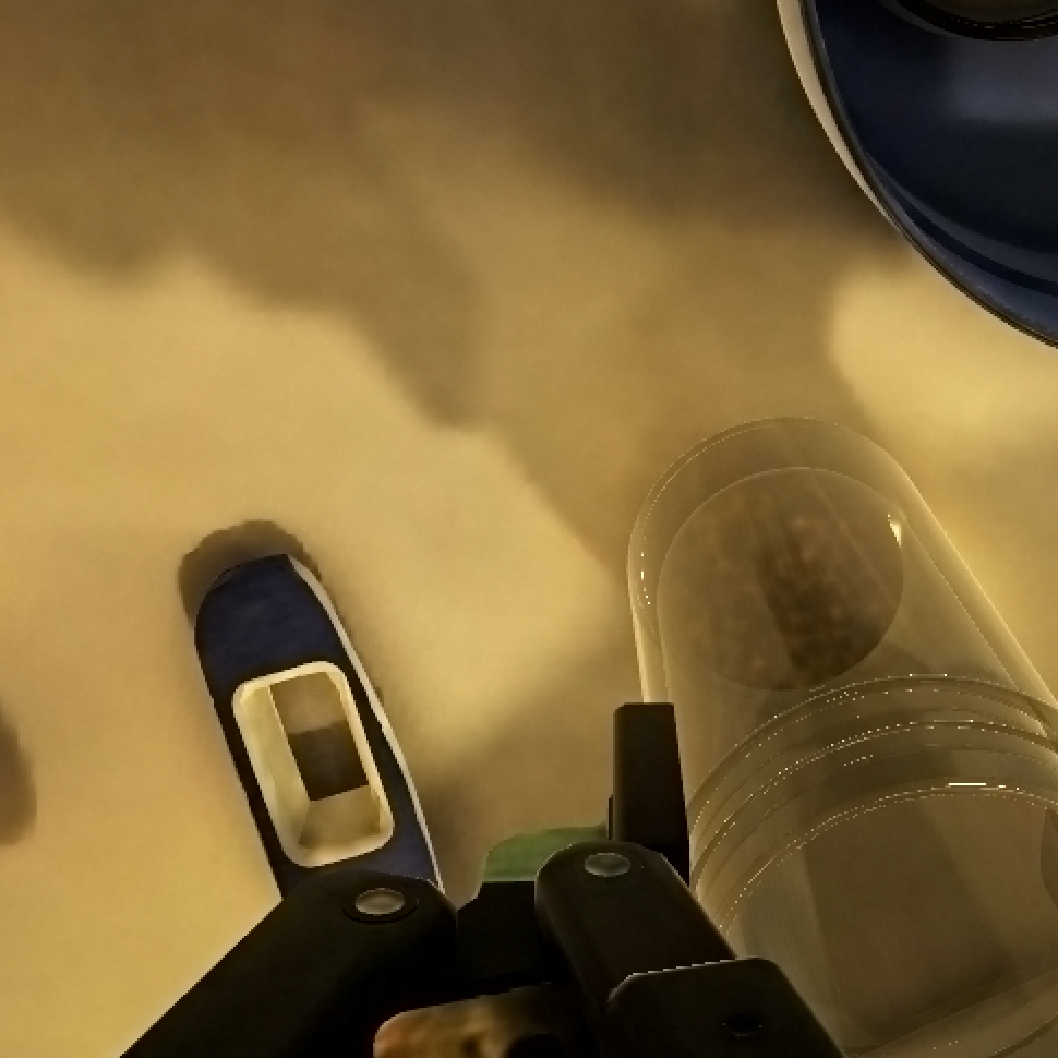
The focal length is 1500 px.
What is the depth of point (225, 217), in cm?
20.7
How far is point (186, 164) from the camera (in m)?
0.204
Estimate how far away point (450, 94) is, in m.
0.202
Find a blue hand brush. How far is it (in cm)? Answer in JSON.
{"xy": [275, 594], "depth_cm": 21.8}
